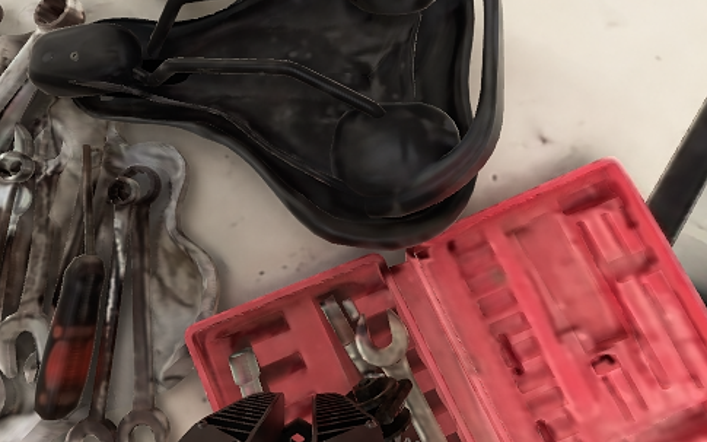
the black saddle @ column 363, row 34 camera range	0.219 metres.
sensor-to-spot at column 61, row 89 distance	0.204 metres.
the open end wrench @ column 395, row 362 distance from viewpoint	0.202 metres.
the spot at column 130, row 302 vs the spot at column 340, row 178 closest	The spot at column 340, row 178.
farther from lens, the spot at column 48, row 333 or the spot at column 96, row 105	The spot at column 96, row 105.
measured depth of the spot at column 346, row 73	0.215 metres.
